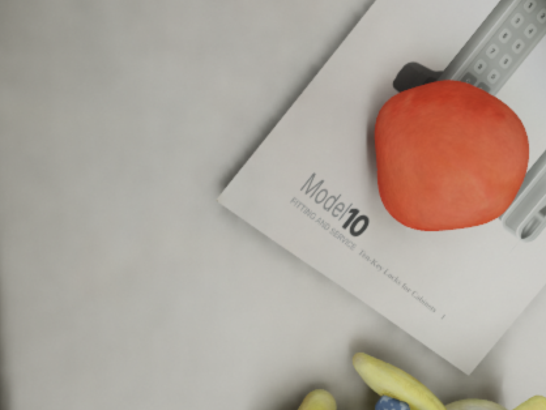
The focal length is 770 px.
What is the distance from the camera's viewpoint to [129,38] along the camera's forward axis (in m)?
0.260

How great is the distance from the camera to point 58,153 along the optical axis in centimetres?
26.8

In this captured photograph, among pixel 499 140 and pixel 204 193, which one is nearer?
pixel 499 140

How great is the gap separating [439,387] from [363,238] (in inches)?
3.65

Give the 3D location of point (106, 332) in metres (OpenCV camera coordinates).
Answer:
(-0.063, 0.048, 0.298)

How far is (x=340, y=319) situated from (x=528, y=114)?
11.5 cm

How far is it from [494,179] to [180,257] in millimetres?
119

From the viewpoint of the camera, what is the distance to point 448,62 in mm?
292

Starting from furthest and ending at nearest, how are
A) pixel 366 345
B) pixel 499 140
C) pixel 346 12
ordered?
1. pixel 366 345
2. pixel 346 12
3. pixel 499 140

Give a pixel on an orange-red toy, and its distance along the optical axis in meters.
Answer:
(448, 141), 0.253 meters

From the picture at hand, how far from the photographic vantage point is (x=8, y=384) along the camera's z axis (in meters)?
0.294

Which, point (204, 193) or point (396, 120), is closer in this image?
point (396, 120)

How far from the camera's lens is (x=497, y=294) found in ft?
1.112

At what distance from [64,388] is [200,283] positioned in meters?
0.065

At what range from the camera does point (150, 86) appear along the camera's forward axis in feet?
0.880

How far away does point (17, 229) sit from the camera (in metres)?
0.274

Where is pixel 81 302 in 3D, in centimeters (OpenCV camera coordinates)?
(-7.1, 3.6, 29.0)

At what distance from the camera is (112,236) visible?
28.5 centimetres
